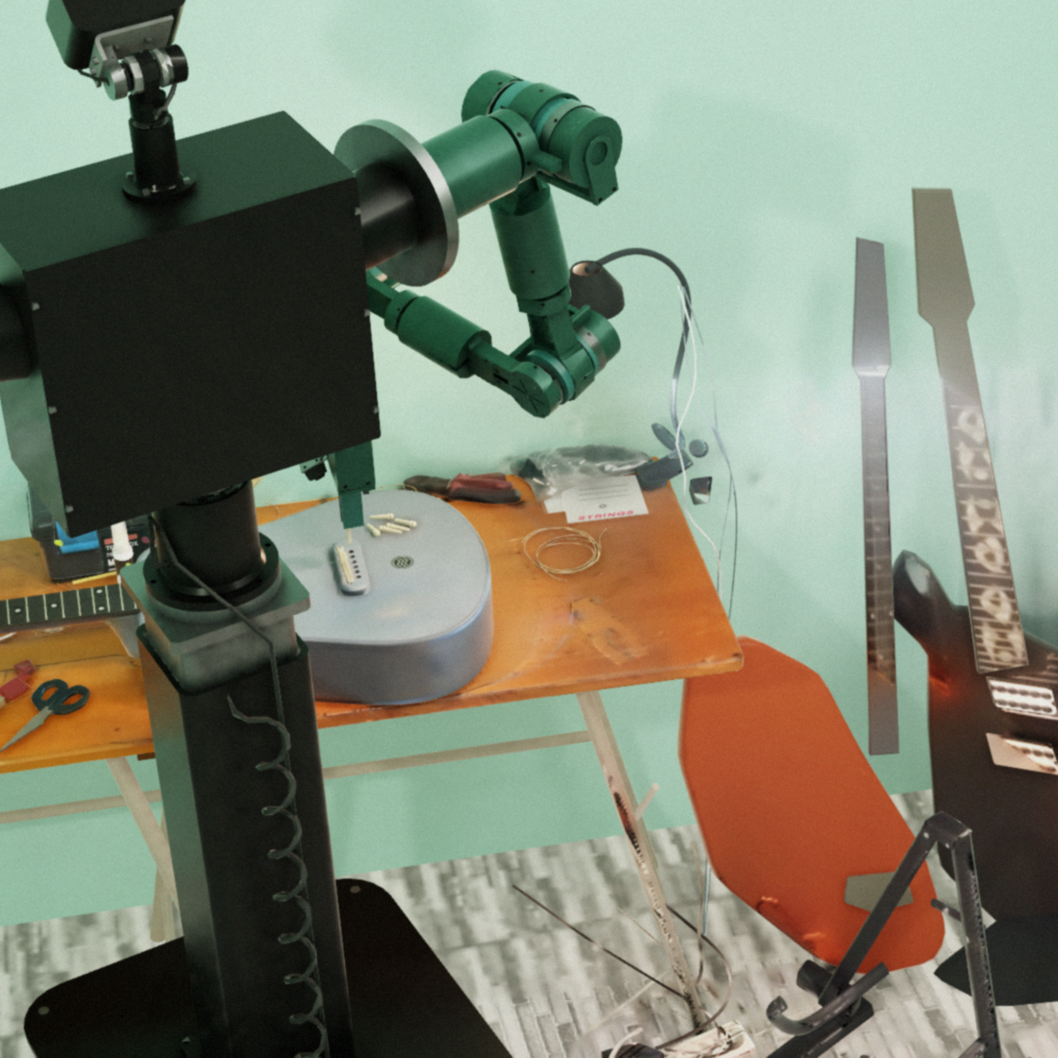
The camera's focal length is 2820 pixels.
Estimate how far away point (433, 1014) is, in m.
3.22
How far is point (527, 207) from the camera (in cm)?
290.2
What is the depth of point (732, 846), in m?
3.59
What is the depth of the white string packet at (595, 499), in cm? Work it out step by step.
Physical span: about 12.4 cm
Endpoints: (545, 505), (641, 494)
Apparent span = sqrt((641 - 545)^2 + (505 - 494)^2) = 97 px
Distance from the camera = focal length * physical span / apparent span = 2820 * 12.4 / 97 = 360.5 cm
